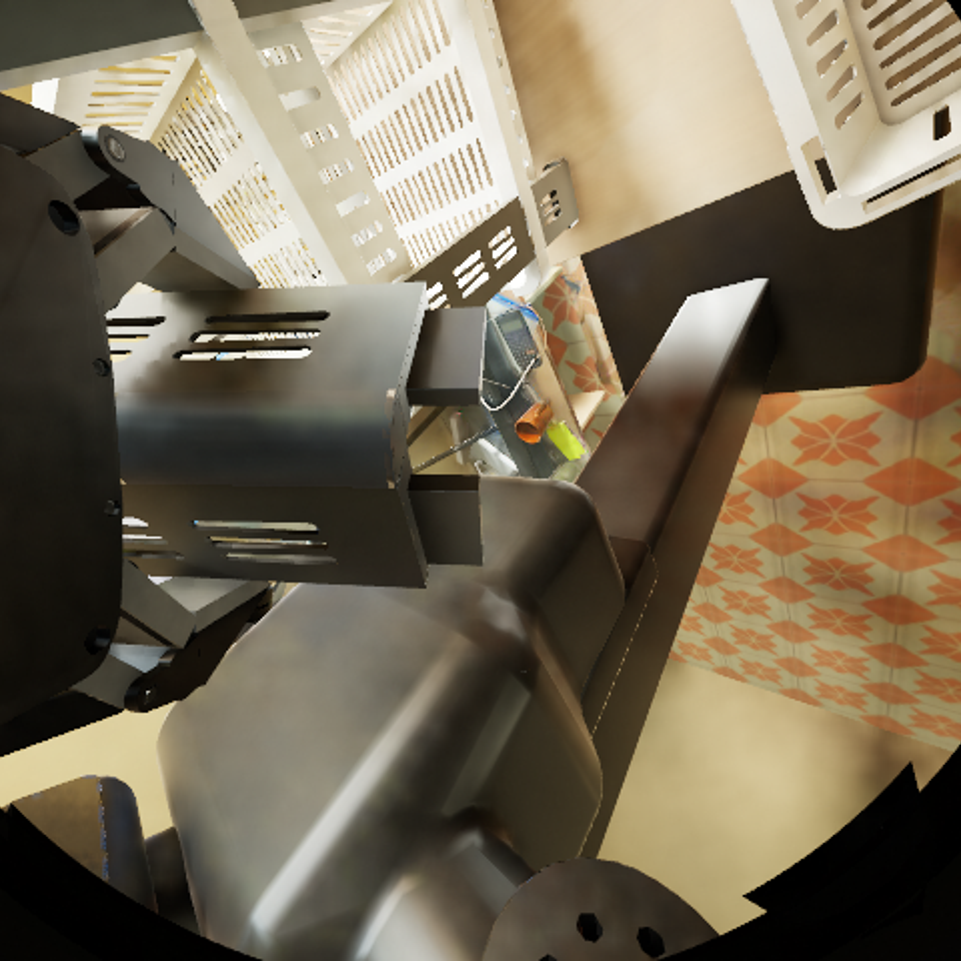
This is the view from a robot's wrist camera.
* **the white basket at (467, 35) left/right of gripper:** right
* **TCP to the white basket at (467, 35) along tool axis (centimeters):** 18
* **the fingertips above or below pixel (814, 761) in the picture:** above
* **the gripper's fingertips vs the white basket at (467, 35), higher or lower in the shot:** lower
